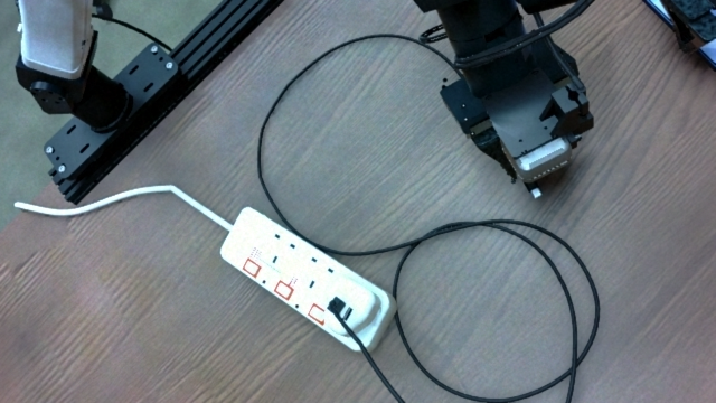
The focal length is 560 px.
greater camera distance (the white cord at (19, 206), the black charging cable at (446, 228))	The white cord.
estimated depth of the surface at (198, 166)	69.5 cm.
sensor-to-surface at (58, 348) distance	66.8 cm.
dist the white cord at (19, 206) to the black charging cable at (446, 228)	57.7 cm.
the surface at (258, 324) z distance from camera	59.9 cm.
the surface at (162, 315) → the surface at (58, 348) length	14.5 cm.
